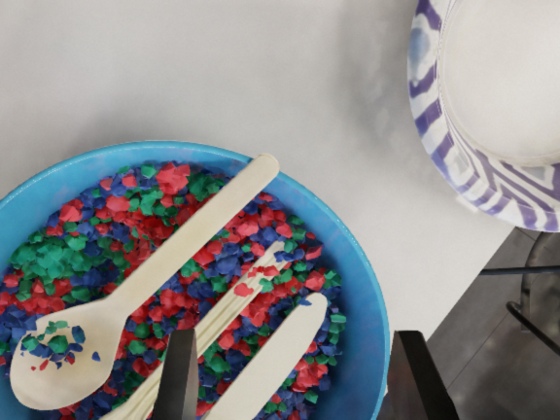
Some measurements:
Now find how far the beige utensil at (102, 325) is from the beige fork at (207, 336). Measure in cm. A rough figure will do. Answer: 5 centimeters
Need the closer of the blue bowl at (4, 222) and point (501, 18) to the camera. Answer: the blue bowl at (4, 222)
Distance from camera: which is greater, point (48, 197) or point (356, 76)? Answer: point (356, 76)
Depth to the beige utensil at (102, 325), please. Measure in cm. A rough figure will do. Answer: 22 centimeters
